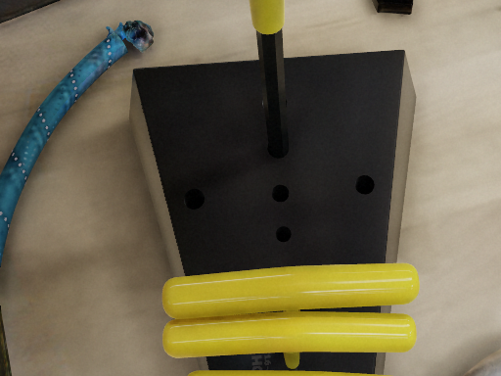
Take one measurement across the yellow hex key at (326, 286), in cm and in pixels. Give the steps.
True size ≈ 7.8 cm
Edges: (162, 297), (418, 280)
Size in pixels = √((418 - 162)² + (297 - 280)²) = 257 px
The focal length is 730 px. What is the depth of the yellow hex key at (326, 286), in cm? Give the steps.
Distance from the camera = focal length × true size / size in pixels = 730 × 7.8 / 257 = 22.2 cm
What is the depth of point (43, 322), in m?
0.34
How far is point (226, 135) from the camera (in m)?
0.34
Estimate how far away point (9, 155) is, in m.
0.38
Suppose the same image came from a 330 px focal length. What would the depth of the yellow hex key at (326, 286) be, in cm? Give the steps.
Distance from the camera = focal length × true size / size in pixels = 330 × 7.8 / 257 = 10.0 cm
